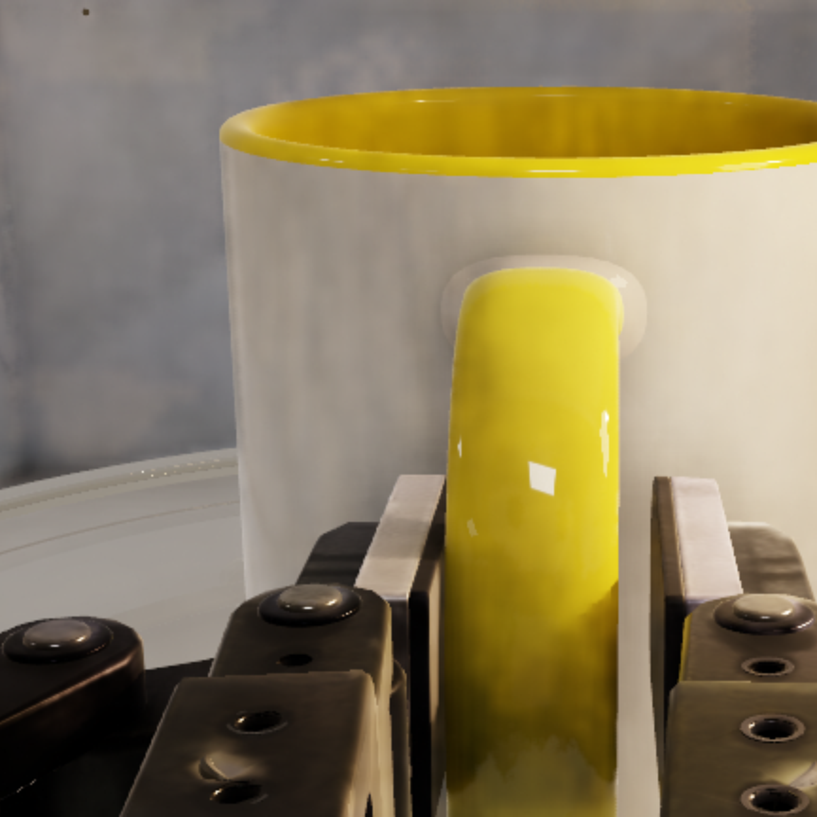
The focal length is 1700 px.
To grab the spot at column 52, row 93, do I steer left or right? Tell me briefly.
Answer: For the spot at column 52, row 93, it's left.
Estimate the left/right move needed to align the gripper with the spot at column 0, row 371. Give it in mm. Tell me briefly.
Answer: 134 millimetres to the left, more or less.
Need the vertical delta between the gripper's pointing axis and the spot at column 52, row 93 in end-effector coordinates. Give it in mm. Tell me briefly.
Answer: Jog 34 millimetres up.
how much further forward from the gripper tips to the spot at column 0, row 371
Give it in mm. Tell me briefly.
Answer: 216 millimetres along the approach axis.
